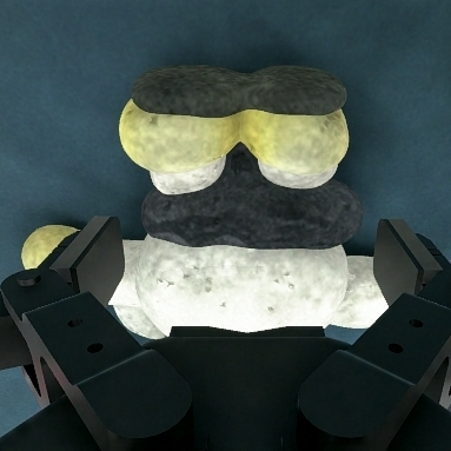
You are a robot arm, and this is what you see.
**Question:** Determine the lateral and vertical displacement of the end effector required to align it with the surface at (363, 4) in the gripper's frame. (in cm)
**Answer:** 3.8 centimeters to the right / 7.4 centimeters up.

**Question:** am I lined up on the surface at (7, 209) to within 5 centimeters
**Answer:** No.

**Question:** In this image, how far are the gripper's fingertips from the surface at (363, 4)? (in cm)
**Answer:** 8.6 centimeters.

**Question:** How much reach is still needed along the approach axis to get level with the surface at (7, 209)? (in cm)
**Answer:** 3.9 centimeters.

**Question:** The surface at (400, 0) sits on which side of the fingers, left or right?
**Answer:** Right.

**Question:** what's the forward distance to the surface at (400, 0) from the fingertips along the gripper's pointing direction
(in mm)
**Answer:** 21 millimeters.

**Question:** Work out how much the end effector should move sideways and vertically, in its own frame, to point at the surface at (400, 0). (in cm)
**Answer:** 5.0 centimeters to the right / 7.5 centimeters up.

